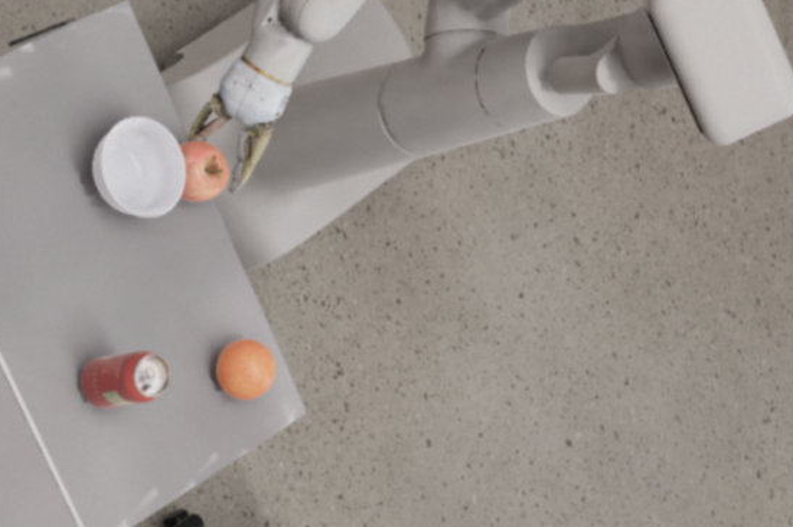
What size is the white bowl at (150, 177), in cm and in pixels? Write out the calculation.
True size ≈ 13.0 cm
Edges: (139, 116), (139, 217)
Size in the image = 217 - 116 = 101 px
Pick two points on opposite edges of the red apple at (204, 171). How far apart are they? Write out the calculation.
True size ≈ 7.4 cm
Edges: (203, 142), (205, 200)
Size in the image = √((205 - 203)² + (200 - 142)²) = 58 px
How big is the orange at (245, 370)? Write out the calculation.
True size ≈ 7.9 cm
Edges: (245, 339), (245, 399)
Size in the image = 399 - 339 = 60 px
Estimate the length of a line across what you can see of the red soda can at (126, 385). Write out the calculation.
True size ≈ 6.3 cm
Edges: (121, 354), (129, 404)
Size in the image = √((129 - 121)² + (404 - 354)²) = 51 px
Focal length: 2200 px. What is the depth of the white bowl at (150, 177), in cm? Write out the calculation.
Depth = focal length × true size / size in the image = 2200 × 13.0 / 101 = 283.2 cm
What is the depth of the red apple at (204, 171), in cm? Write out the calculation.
Depth = focal length × true size / size in the image = 2200 × 7.4 / 58 = 280.7 cm
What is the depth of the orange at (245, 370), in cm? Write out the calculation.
Depth = focal length × true size / size in the image = 2200 × 7.9 / 60 = 289.7 cm
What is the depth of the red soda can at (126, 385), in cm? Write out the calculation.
Depth = focal length × true size / size in the image = 2200 × 6.3 / 51 = 271.8 cm
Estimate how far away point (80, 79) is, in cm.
282.4
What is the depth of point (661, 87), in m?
3.037
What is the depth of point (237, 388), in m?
2.867
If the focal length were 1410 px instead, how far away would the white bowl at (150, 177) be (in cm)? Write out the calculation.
Depth = focal length × true size / size in the image = 1410 × 13.0 / 101 = 181.5 cm
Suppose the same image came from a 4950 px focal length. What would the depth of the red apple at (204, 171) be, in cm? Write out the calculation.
Depth = focal length × true size / size in the image = 4950 × 7.4 / 58 = 631.6 cm
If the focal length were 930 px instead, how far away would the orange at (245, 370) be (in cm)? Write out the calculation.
Depth = focal length × true size / size in the image = 930 × 7.9 / 60 = 122.5 cm
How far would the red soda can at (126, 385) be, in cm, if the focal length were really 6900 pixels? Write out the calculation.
Depth = focal length × true size / size in the image = 6900 × 6.3 / 51 = 852.4 cm
